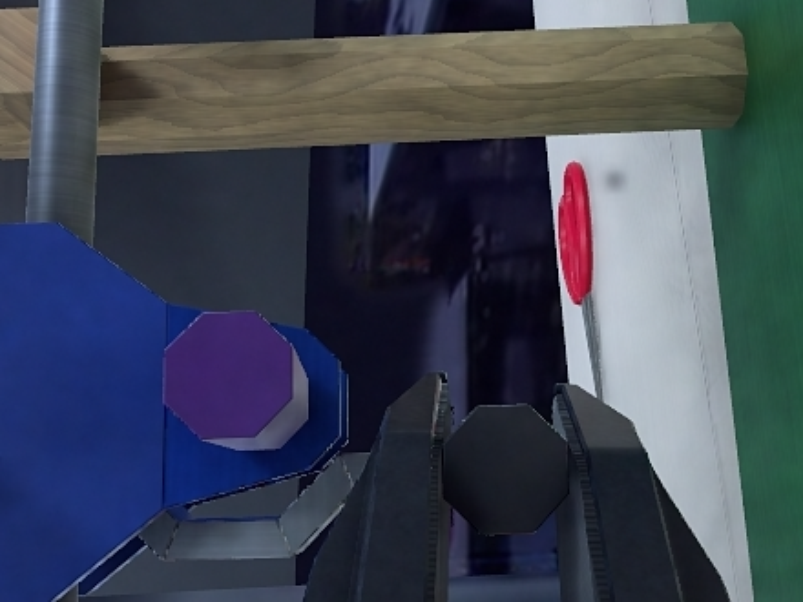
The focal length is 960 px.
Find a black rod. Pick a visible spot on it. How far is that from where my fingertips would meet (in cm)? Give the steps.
Where the fingertips would meet: at (499, 392), depth ≈ 13.8 cm
Black rod: at (519, 449), depth ≈ 10.7 cm
Forward = object depth - fingertip depth = 10.7 - 13.8 = -3.1 cm
Right of the fingertips ≈ 0.1 cm
Down from the fingertips ≈ 0.2 cm
Total distance = √(forward² + right² + down²) = √((-3.1)² + 0.1² + 0.2²) = 3.1 cm
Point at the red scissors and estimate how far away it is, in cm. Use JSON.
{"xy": [581, 258], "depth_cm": 54.3}
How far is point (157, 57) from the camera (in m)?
0.227
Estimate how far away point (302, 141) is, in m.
0.235
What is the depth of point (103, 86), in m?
0.224
